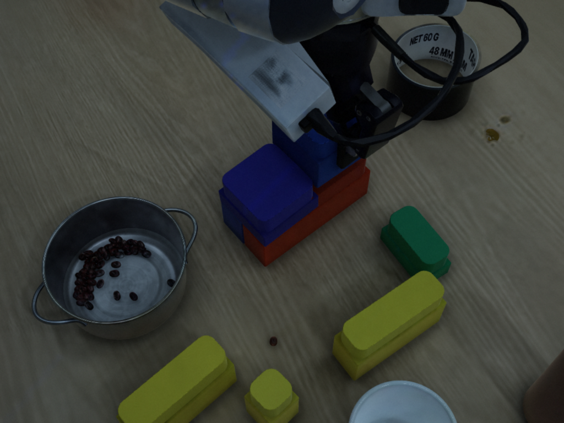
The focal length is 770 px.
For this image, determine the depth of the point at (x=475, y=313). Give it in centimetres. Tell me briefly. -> Around 67.7 cm.
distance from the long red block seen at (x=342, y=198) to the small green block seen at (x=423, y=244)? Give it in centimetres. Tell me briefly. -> Just about 8.8 cm.
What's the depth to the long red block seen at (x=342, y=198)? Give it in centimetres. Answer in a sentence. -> The depth is 70.9 cm.
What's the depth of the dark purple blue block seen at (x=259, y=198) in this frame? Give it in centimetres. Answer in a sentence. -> It's about 64.8 cm away.
